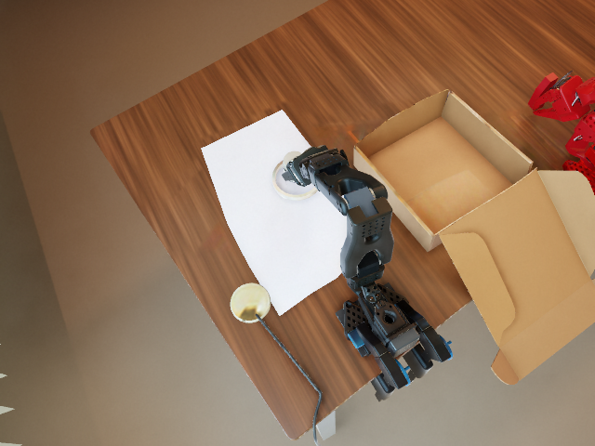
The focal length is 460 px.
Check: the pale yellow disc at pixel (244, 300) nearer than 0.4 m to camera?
No.

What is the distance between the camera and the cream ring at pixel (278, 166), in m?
Approx. 0.86 m.

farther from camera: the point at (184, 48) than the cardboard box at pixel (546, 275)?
Yes.

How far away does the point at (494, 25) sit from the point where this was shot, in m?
Approx. 1.01 m.

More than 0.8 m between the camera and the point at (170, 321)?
Yes.

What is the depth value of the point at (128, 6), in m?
Approx. 2.32 m.

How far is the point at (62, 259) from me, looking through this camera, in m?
Approx. 1.67 m.

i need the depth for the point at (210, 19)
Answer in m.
Approx. 2.23 m.

